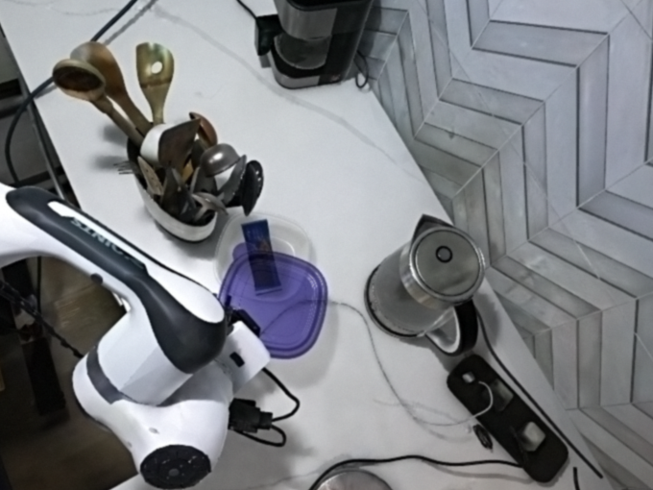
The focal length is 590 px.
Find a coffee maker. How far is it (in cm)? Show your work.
Position in the image: (298, 14)
Edges: (278, 15), (365, 23)
Size in pixels = √((365 − 278)² + (23 − 15)²) = 87 px
Actual size ≈ 16.2 cm
Distance = focal length × actual size / size in pixels = 590 × 16.2 / 87 = 109.9 cm
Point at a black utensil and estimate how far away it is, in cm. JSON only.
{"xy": [249, 197], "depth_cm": 84.6}
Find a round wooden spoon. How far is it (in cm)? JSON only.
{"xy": [66, 78], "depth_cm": 83.8}
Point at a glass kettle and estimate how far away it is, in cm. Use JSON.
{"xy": [437, 293], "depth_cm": 88.4}
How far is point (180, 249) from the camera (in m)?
1.073
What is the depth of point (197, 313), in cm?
58.3
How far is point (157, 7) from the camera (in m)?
1.244
